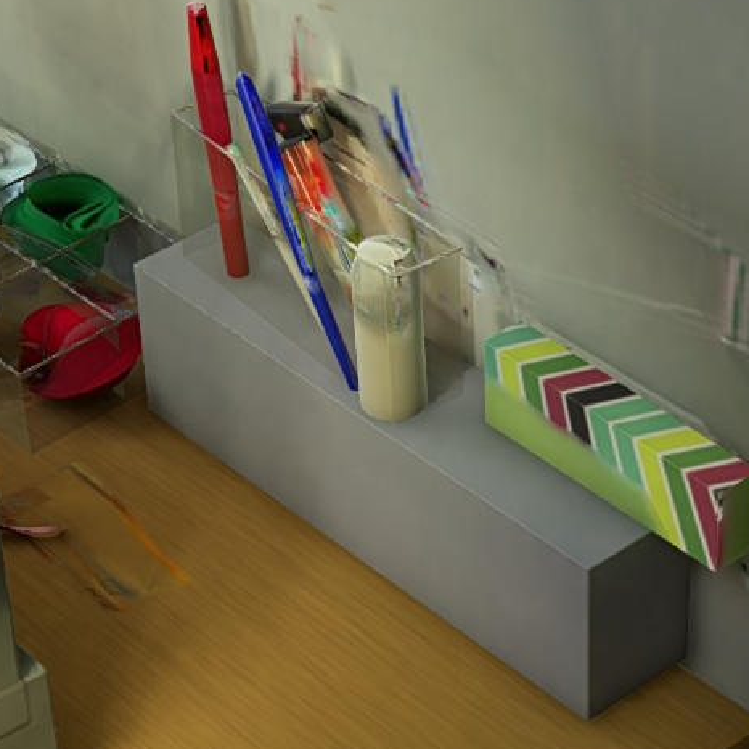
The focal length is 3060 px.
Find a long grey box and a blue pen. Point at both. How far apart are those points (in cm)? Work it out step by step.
Long grey box: pixel (608, 585), depth ~ 145.2 cm
Blue pen: pixel (257, 114), depth ~ 150.1 cm
Gap across the image ~ 28.6 cm
Depth gap = 150.1 - 145.2 = 4.9 cm
Distance = sqrt(gap across the image**2 + depth gap**2) = sqrt(28.6**2 + 4.9**2) = 29.0 cm
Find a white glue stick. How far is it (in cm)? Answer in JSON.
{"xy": [362, 278], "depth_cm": 148.1}
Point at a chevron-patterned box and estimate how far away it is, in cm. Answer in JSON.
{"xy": [675, 481], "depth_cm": 142.4}
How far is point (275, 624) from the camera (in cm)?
155.3
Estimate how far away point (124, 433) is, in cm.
167.9
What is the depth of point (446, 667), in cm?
152.7
